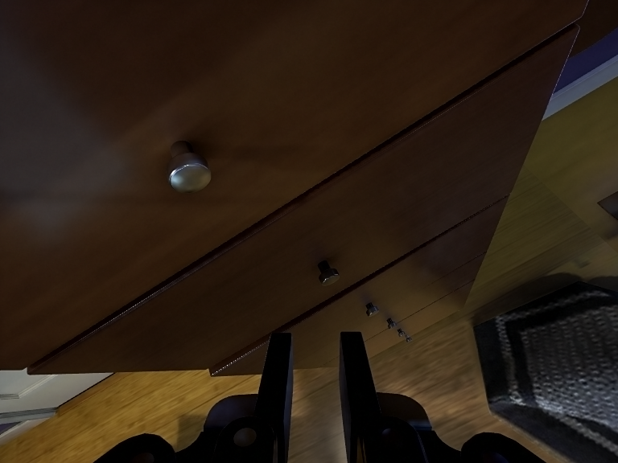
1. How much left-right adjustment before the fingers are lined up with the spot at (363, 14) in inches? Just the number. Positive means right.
+0.6
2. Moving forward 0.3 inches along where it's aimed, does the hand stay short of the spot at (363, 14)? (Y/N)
Y
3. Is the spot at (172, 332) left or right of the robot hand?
left
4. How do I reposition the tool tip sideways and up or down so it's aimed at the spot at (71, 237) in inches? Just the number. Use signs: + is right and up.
-3.8, +1.4
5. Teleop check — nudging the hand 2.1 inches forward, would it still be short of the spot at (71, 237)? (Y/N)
N
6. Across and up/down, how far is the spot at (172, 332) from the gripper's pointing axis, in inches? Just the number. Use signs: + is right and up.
-3.9, -2.2
